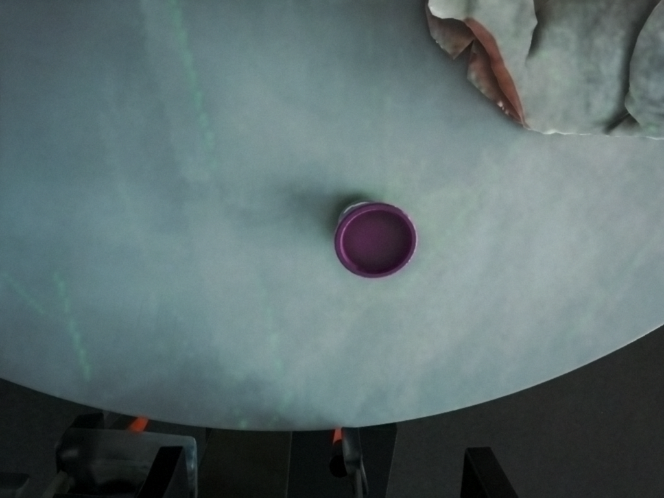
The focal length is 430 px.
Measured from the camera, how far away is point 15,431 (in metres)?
1.214

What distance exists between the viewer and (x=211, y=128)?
0.955ft

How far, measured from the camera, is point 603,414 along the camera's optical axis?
1.259 m

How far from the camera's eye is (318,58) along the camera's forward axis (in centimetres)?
28.1

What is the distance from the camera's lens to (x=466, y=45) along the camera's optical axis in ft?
0.908

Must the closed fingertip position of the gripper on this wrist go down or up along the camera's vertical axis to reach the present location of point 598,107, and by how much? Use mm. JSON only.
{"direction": "up", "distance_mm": 141}

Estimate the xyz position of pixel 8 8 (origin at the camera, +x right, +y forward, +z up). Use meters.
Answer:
(-0.200, 0.266, 0.148)

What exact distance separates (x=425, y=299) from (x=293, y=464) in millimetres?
826

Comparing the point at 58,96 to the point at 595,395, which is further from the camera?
the point at 595,395

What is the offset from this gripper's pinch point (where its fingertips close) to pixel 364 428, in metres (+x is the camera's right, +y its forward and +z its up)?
(0.075, 0.832, -0.342)

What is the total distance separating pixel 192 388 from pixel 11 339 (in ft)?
0.462

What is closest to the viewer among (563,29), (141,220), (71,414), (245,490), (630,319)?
(563,29)

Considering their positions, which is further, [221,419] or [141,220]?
[221,419]

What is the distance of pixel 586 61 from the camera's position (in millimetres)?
223

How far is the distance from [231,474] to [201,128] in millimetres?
314

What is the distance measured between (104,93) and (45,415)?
126.1 cm

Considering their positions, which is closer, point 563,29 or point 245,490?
point 563,29

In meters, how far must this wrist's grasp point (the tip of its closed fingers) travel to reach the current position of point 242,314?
0.199

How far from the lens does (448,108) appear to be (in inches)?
11.54

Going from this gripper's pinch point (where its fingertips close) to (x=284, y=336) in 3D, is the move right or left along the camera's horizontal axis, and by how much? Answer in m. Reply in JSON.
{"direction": "left", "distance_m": 0.036}

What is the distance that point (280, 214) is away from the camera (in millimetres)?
310

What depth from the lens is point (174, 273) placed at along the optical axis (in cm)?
32.0

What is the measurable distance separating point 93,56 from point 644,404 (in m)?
1.554

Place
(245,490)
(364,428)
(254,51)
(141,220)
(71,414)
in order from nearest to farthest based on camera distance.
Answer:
(254,51)
(141,220)
(245,490)
(364,428)
(71,414)

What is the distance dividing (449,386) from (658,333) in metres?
1.160

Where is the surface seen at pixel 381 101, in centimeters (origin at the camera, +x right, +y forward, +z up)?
(3.3, 29.0, 9.9)

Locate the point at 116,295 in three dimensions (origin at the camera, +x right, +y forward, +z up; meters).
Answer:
(-0.162, 0.323, -0.035)
